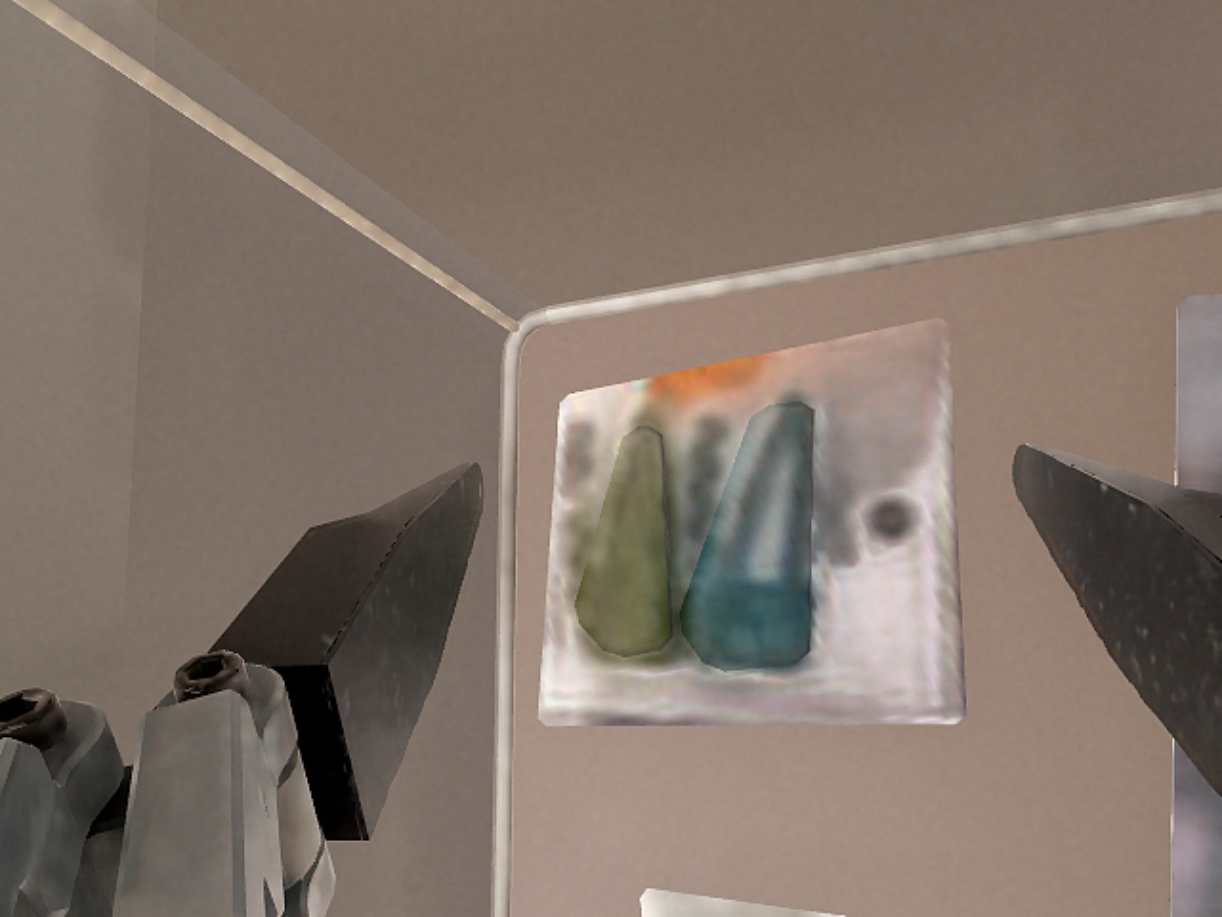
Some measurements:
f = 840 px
Input: How wide does the hand have to open to take the hair clip card at pixel (800, 478)?
Output: 6.8 cm
